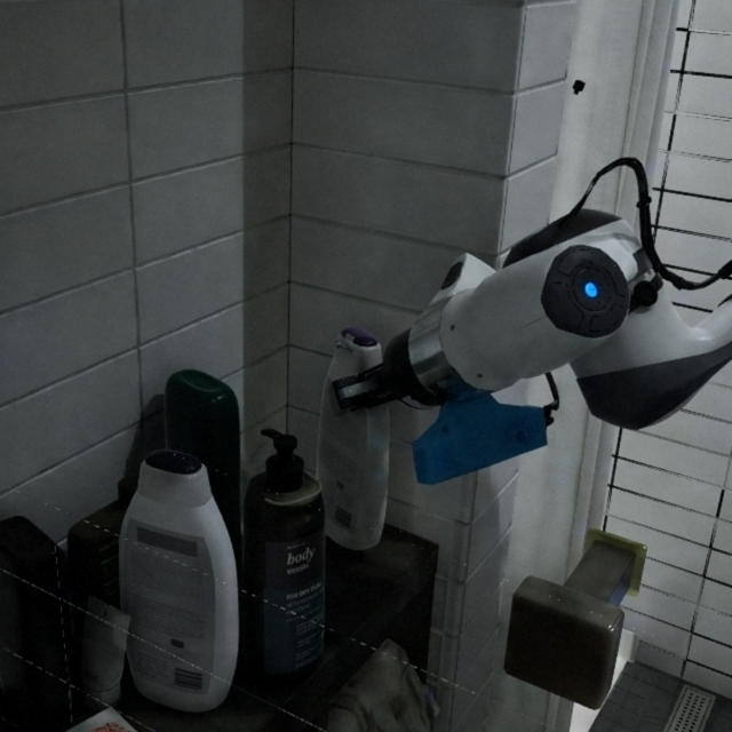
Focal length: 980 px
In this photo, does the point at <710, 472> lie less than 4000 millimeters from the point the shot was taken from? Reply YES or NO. YES
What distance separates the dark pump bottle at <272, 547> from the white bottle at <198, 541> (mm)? 69 millimeters
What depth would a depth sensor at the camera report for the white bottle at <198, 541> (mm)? 756 millimeters
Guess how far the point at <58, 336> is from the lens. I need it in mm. 794 millimeters
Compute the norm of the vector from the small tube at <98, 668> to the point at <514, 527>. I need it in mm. 672 millimeters
